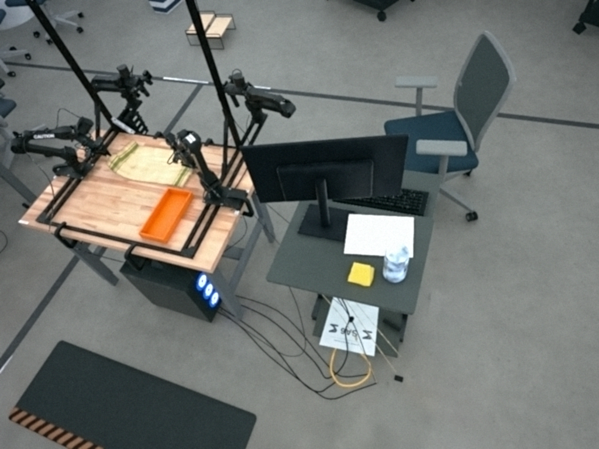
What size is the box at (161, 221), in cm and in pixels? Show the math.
Physical size ≈ 32.0 cm
Edges: (151, 240), (181, 190)
Size in the image = √((181 - 151)² + (240 - 190)²) = 58 px
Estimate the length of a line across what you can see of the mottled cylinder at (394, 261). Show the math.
Physical size ≈ 8.6 cm
Edges: (384, 261), (407, 263)
Size in the image = √((407 - 384)² + (263 - 261)²) = 23 px
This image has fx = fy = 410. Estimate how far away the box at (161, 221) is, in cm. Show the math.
Depth = focal length × physical size / size in the image = 410 × 32.0 / 58 = 226.2 cm
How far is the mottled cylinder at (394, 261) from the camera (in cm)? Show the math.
Depth = focal length × physical size / size in the image = 410 × 8.6 / 23 = 153.3 cm
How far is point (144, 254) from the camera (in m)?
2.068
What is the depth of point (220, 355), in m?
2.562
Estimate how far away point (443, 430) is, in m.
2.162
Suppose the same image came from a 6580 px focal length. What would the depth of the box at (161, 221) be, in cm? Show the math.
Depth = focal length × physical size / size in the image = 6580 × 32.0 / 58 = 3630.3 cm
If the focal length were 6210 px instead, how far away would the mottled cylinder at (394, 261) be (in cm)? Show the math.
Depth = focal length × physical size / size in the image = 6210 × 8.6 / 23 = 2322.0 cm
